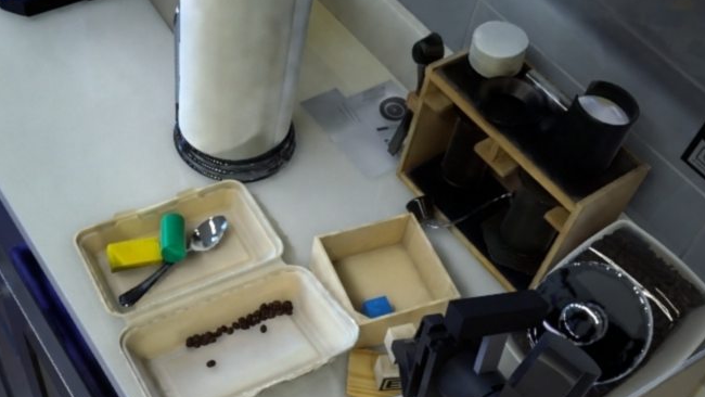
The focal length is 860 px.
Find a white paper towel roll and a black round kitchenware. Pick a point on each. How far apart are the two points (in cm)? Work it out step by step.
White paper towel roll: at (232, 84), depth ≈ 100.2 cm
Black round kitchenware: at (521, 98), depth ≈ 99.4 cm
Gap across the image ≈ 33.6 cm
Depth gap = 100.2 − 99.4 = 0.8 cm
Straight-line distance = √(gap across the image² + depth gap²) = √(33.6² + 0.8²) = 33.6 cm
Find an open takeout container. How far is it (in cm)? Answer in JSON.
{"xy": [200, 388], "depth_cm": 93.1}
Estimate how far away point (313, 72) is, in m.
1.286
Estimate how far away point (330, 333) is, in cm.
97.4
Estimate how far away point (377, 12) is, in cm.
127.2
